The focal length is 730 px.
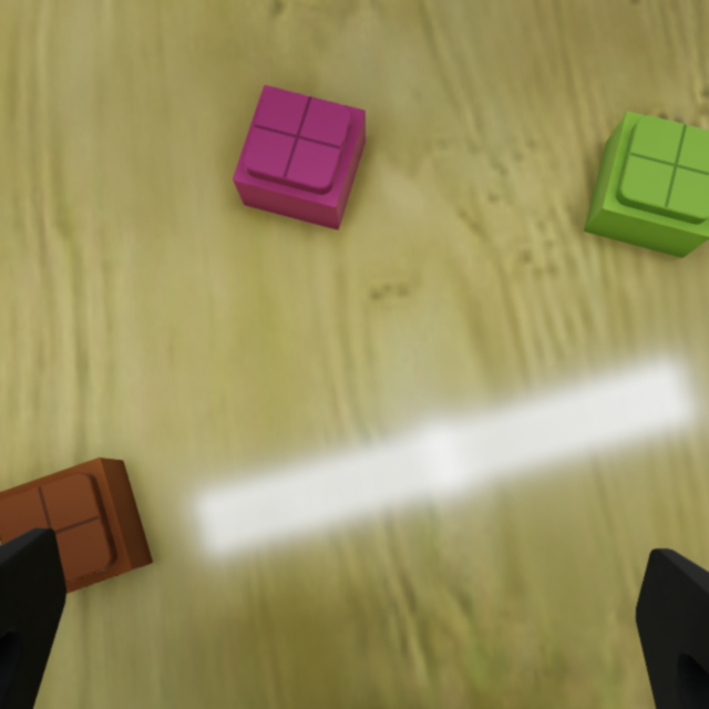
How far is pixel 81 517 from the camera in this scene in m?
0.194

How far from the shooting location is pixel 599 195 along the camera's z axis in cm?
22.1

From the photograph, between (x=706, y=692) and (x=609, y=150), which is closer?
(x=706, y=692)

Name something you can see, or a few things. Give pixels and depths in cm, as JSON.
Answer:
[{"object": "green square brick", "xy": [661, 208], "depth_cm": 20.7}, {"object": "pink square brick", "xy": [281, 146], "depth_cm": 21.2}]

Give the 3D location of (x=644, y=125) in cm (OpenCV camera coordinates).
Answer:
(8.3, -6.6, 21.1)

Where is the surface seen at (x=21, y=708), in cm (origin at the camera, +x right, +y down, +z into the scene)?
(-4.6, 4.9, 10.1)

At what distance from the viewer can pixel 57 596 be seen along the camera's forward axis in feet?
0.368

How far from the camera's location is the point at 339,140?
21.2 cm

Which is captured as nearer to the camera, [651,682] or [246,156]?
[651,682]

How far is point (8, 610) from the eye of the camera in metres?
0.096

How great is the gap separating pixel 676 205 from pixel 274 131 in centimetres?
11.6

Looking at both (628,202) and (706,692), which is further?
(628,202)

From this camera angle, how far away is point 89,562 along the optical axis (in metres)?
0.192

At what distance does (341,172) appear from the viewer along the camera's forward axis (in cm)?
21.5

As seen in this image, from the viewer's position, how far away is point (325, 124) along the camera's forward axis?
0.698 feet

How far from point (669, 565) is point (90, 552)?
0.146 metres

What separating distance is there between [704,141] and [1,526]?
0.724 ft

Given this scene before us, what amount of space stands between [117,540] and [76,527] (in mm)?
11
